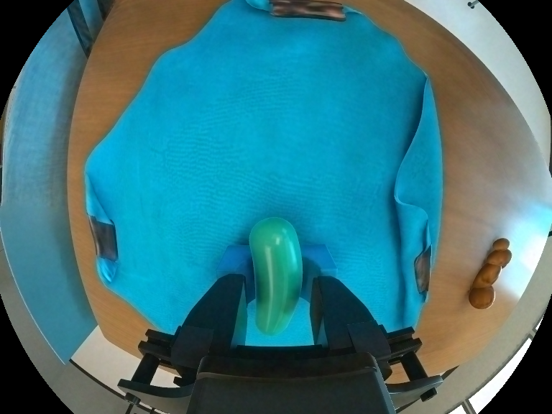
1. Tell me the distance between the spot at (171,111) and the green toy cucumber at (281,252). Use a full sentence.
The spot at (171,111) and the green toy cucumber at (281,252) are 9.8 cm apart.
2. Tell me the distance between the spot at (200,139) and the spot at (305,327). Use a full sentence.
The spot at (200,139) and the spot at (305,327) are 15.3 cm apart.
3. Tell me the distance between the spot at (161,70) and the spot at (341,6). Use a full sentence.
The spot at (161,70) and the spot at (341,6) are 11.8 cm apart.
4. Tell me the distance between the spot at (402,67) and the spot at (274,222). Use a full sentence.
The spot at (402,67) and the spot at (274,222) are 12.7 cm apart.
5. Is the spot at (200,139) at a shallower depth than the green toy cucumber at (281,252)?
no
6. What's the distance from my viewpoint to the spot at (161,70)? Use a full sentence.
The distance between the lens and the spot at (161,70) is 8.7 cm.
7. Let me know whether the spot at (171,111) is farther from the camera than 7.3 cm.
yes
